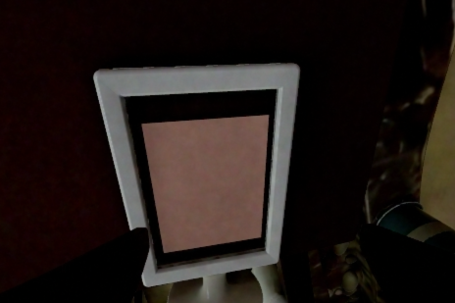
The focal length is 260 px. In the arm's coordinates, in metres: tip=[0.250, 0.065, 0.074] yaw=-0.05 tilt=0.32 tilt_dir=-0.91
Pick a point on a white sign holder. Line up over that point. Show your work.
White sign holder: pixel (233, 130)
Where the gripper would land: (220, 153)
Offset right in the image ≈ 0.010 m
Offset up in the image ≈ 0.016 m
Image right, in the arm's axes = (cos(yaw), sin(yaw)) = (cos(-0.05), sin(-0.05)) = (0.999, -0.050)
Image up, in the arm's axes = (-sin(yaw), cos(yaw)) = (0.050, 0.999)
Move = offset right * image right + offset up * image up = 0.010 * (0.999, -0.050) + 0.016 * (0.050, 0.999) = (0.011, 0.015) m
Goal = tip + move = (0.250, 0.065) + (0.011, 0.015) = (0.261, 0.080) m
Length of the move = sqrt(0.011^2 + 0.015^2) = 0.019 m
Lined up to begin with (within 0.02 m)? 0.019 < 0.02, so yes
